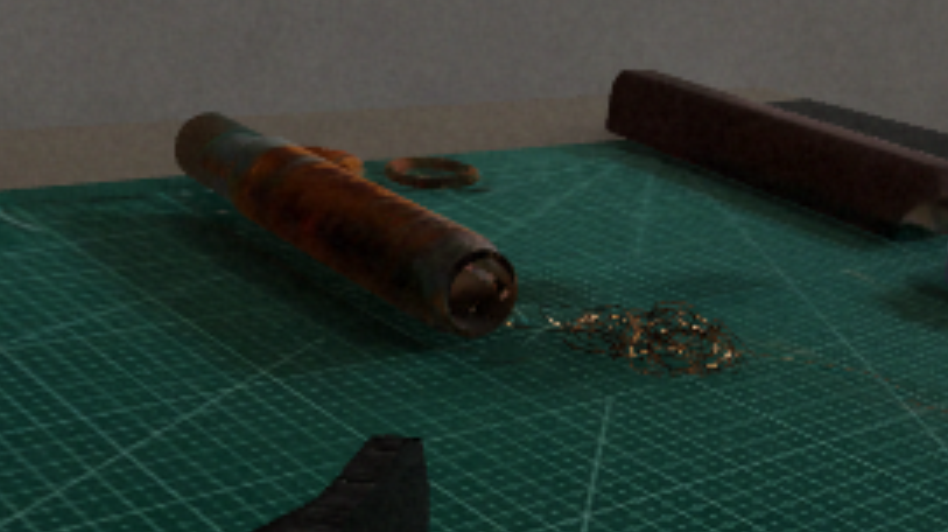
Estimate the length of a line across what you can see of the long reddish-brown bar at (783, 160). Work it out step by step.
Actual span ≈ 3.6 cm
Endpoints: (773, 195), (797, 116)
Span in pixels = √((797 - 773)² + (195 - 116)²) = 83 px
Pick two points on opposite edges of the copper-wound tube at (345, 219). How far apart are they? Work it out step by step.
Actual span ≈ 2.8 cm
Endpoints: (325, 262), (366, 179)
Span in pixels = √((366 - 325)² + (262 - 179)²) = 93 px
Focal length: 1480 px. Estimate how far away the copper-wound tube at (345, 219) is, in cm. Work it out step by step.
Distance from the camera = focal length · actual span / span in pixels = 1480 · 2.8 / 93 = 44.6 cm
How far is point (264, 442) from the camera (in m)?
0.345
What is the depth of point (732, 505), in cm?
34.1
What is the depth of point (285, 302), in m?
0.437
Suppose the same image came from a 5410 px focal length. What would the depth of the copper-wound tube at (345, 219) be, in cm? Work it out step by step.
Distance from the camera = focal length · actual span / span in pixels = 5410 · 2.8 / 93 = 162.9 cm
